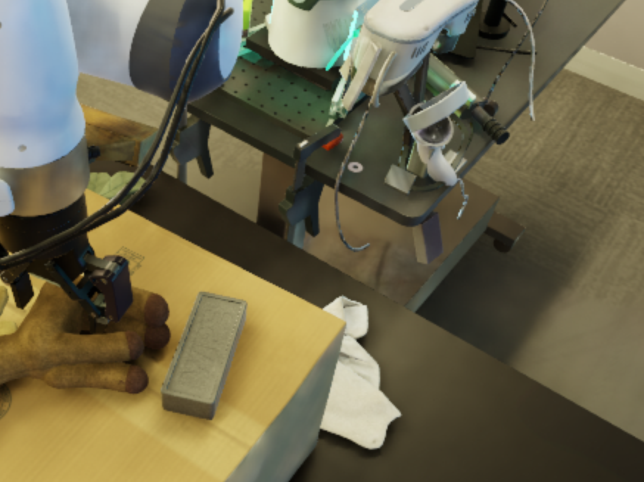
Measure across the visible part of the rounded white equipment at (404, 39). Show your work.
True size: about 9.8 cm
Edges: (377, 2), (422, 63)
Size in the image = sqrt((422 - 377)^2 + (63 - 2)^2) = 76 px
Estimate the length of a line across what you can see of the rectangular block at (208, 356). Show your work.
True size: about 5.2 cm
Edges: (178, 346), (231, 364)
Size in the image = sqrt((231 - 178)^2 + (364 - 346)^2) = 56 px
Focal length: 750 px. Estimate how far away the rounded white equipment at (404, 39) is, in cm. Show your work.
Distance = focal length * true size / size in the image = 750 * 9.8 / 76 = 96.7 cm
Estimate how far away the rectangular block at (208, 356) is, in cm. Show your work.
Distance = focal length * true size / size in the image = 750 * 5.2 / 56 = 69.6 cm
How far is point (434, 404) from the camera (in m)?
1.01
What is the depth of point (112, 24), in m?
0.49
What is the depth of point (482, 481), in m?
0.95
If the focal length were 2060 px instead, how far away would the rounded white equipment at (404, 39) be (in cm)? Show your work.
Distance = focal length * true size / size in the image = 2060 * 9.8 / 76 = 265.6 cm
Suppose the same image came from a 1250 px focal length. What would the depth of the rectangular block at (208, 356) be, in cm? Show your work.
Distance = focal length * true size / size in the image = 1250 * 5.2 / 56 = 116.1 cm
